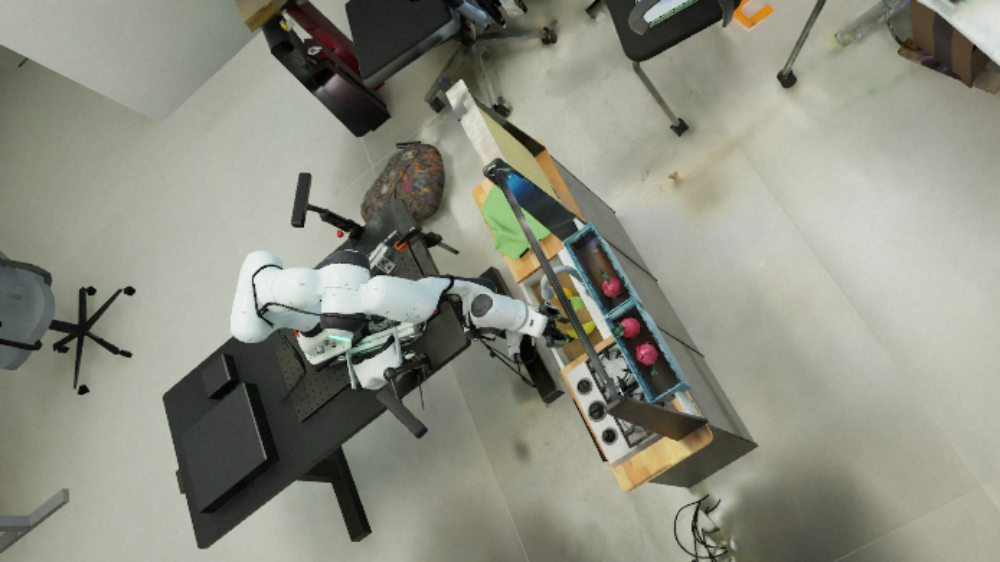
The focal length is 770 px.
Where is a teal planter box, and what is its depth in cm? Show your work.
Location: (590, 254)
Opposite edges: (577, 232), (621, 306)
Size in pixels = sqrt((621 - 577)^2 + (306 - 232)^2) = 86 px
Physical size ≈ 24.2 cm
Depth = focal length * physical size / size in pixels = 770 * 24.2 / 86 = 216.7 cm
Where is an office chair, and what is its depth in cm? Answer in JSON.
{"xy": [386, 12], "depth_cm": 302.6}
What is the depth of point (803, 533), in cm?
233.6
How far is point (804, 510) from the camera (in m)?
2.351
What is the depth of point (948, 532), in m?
2.161
